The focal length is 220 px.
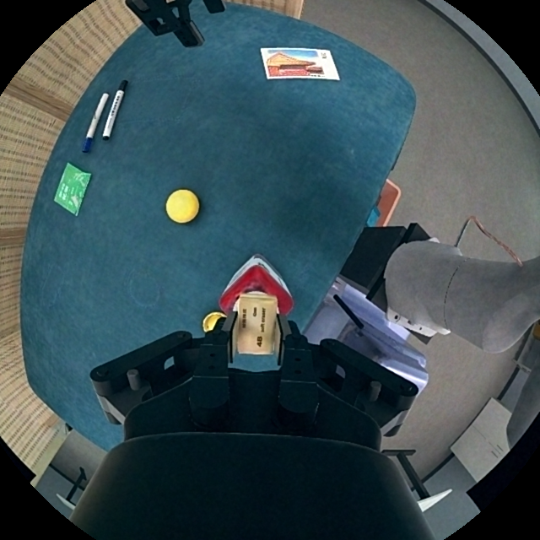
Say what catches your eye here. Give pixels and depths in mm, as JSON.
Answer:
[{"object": "white marker", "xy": [110, 119], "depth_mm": 280}, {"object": "green square packet", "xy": [72, 189], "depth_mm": 305}, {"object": "rectangular picture card", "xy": [307, 58], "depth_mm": 291}, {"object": "cream eraser block", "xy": [256, 335], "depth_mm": 152}, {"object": "yellow ball", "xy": [184, 212], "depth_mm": 294}]

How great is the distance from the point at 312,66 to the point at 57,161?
0.588 m

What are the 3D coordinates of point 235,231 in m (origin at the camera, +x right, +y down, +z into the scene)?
(-0.054, -0.061, 0.345)

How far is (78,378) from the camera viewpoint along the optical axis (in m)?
0.382

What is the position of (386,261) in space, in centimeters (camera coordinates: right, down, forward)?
(21.4, -1.5, 36.7)

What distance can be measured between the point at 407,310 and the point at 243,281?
26.9 cm

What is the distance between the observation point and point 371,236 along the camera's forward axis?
0.462m

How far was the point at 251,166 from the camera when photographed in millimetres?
329

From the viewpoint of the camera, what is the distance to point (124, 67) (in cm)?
26.7

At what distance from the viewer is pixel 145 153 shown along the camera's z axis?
1.027 ft

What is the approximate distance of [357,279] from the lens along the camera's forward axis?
0.420m

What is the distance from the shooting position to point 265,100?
1.012 ft

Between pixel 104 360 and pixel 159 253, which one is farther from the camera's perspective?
pixel 104 360

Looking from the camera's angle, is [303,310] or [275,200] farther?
[303,310]

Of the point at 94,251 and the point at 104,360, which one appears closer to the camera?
the point at 94,251

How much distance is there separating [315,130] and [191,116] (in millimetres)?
219

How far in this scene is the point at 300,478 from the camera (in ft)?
0.061

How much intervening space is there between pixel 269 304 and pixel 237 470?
12.9cm
